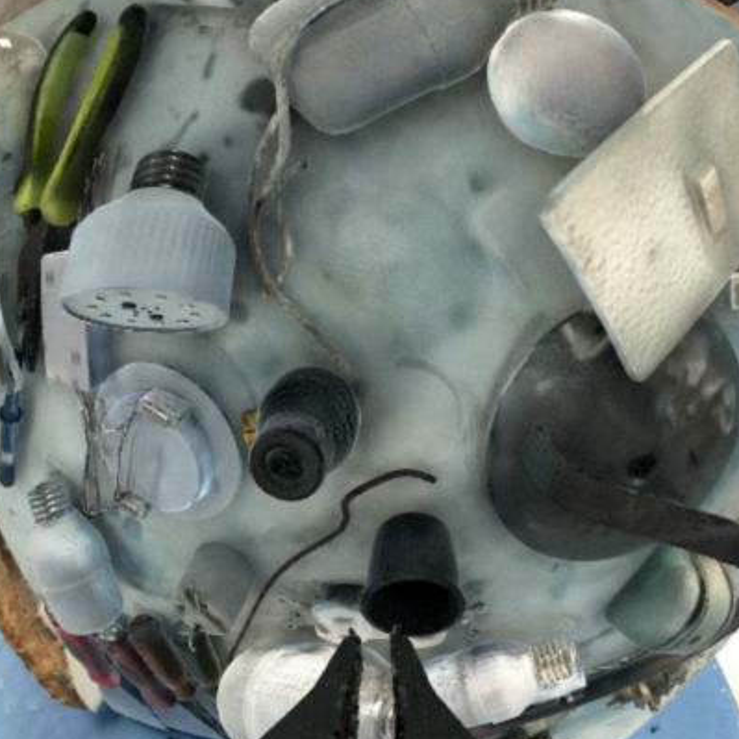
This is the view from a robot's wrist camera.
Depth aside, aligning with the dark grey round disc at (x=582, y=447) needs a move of 7.6 centimeters right and 5.2 centimeters up.
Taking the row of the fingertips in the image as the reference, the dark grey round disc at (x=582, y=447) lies above it.
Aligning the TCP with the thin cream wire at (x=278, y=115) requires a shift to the left.
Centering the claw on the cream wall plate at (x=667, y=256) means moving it 8.3 centimeters right and 12.2 centimeters up.
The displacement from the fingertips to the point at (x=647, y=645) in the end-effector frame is 14.0 centimeters right, 5.7 centimeters down and 2.5 centimeters forward.
